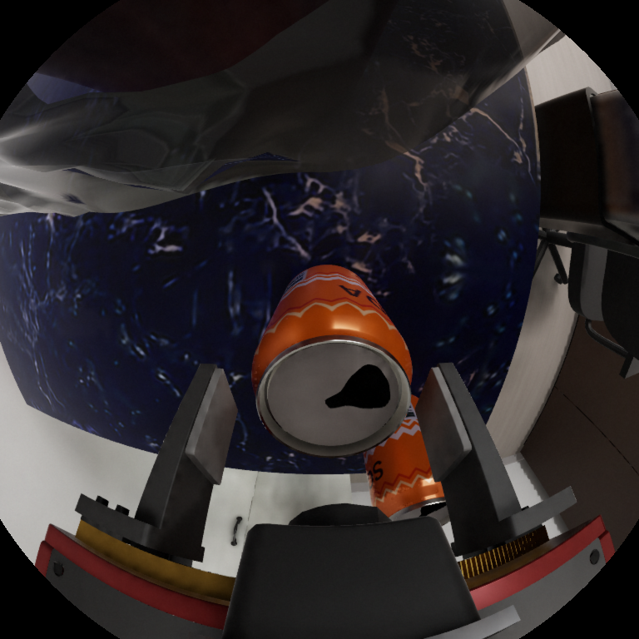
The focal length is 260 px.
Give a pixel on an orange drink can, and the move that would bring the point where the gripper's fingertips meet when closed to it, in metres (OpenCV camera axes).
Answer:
(317, 356), offset (-0.004, -0.017, -0.015)

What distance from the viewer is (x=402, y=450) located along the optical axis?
0.511 ft

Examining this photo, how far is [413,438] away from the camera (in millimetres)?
163

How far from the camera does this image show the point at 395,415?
93 millimetres

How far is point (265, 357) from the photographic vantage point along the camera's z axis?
89 millimetres

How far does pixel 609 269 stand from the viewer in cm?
34.8

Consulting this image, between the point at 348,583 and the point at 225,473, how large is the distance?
4.154 ft

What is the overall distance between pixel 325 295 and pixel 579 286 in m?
0.828

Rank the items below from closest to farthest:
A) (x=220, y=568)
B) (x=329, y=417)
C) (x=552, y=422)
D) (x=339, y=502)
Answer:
(x=329, y=417)
(x=220, y=568)
(x=339, y=502)
(x=552, y=422)

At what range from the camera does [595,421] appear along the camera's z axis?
0.743 metres

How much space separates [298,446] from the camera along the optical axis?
96 mm

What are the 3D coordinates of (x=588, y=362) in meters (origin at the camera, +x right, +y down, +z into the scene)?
(1.488, 0.237, 0.865)

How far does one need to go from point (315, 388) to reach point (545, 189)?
35.1 cm

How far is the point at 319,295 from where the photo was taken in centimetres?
10.2

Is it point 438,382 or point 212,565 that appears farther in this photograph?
point 212,565

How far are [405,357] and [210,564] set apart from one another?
106.4cm

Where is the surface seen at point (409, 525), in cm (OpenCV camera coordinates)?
(1.0, 2.4, 2.2)

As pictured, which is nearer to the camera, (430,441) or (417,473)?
(430,441)
